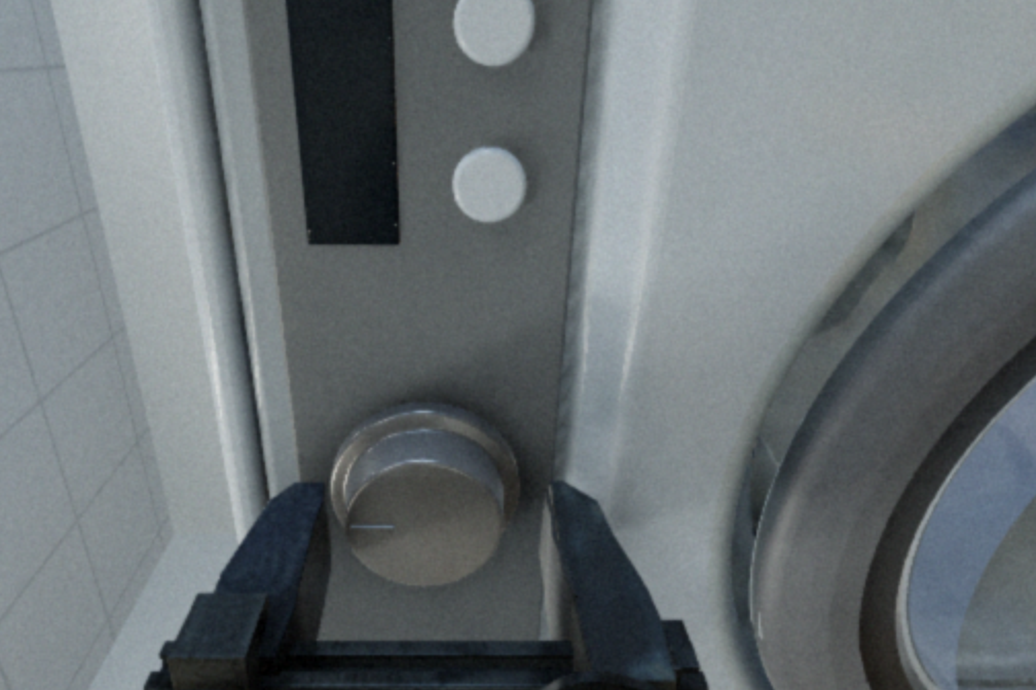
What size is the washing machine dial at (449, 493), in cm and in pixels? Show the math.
True size ~ 4.9 cm
Opposite edges: (330, 493), (519, 493)
Size in the image = 519 - 330 = 189 px
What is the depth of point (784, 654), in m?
0.168
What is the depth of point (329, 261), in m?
0.145
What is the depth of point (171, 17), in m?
0.124
